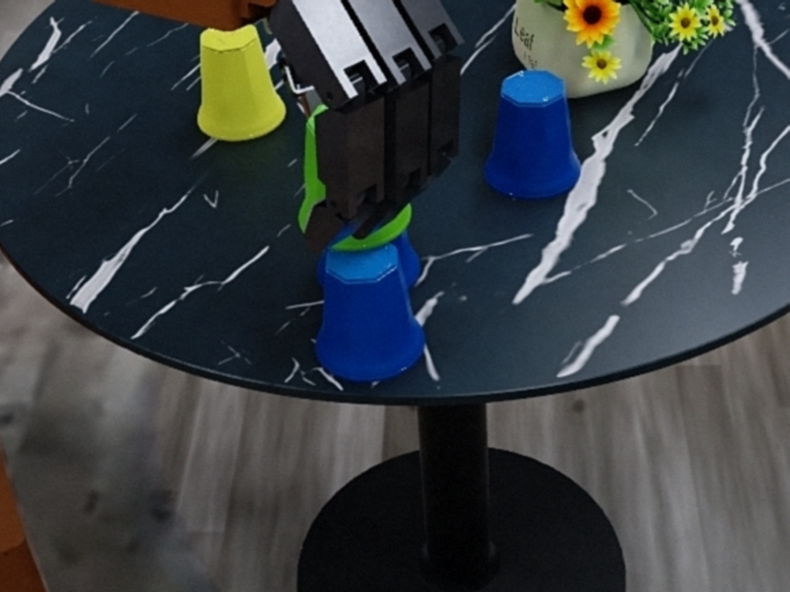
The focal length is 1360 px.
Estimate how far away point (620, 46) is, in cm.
109.6
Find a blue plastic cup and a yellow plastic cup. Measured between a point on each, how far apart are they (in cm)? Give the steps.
Blue plastic cup: at (545, 155), depth ≈ 101.1 cm
Yellow plastic cup: at (241, 100), depth ≈ 110.6 cm
Offset in the image plane ≈ 24.1 cm
Depth offset = 110.6 − 101.1 = 9.5 cm
Straight-line distance = √(offset in the image plane² + depth offset²) = √(24.1² + 9.5²) = 25.9 cm
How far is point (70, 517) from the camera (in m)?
1.772
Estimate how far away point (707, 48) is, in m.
1.168
